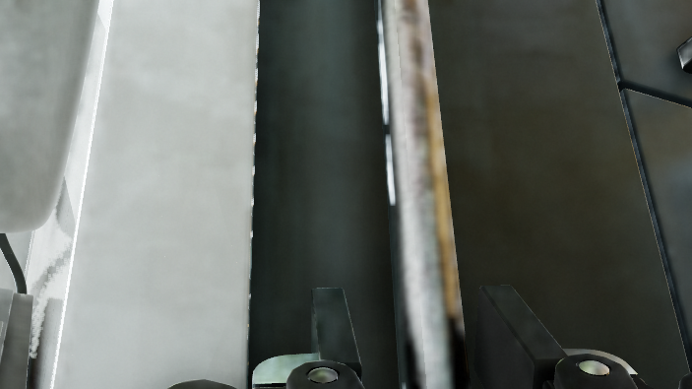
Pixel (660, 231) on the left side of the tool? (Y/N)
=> N
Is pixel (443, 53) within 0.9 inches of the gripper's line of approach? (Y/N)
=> N
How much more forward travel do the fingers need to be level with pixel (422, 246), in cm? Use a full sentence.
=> The forward distance from the fingertips along the gripper's axis to pixel (422, 246) is 1.0 centimetres.
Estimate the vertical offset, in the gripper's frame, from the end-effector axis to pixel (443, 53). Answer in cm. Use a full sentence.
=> The up/down move of the end effector in its own frame that lines it up with pixel (443, 53) is 5.1 centimetres up.
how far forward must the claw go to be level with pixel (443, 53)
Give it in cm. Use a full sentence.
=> In the pointing direction, the distance still to close between the jaws and pixel (443, 53) is 10.5 centimetres.
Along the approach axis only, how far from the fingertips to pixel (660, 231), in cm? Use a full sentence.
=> To be level with pixel (660, 231), the gripper must still advance 8.6 centimetres.
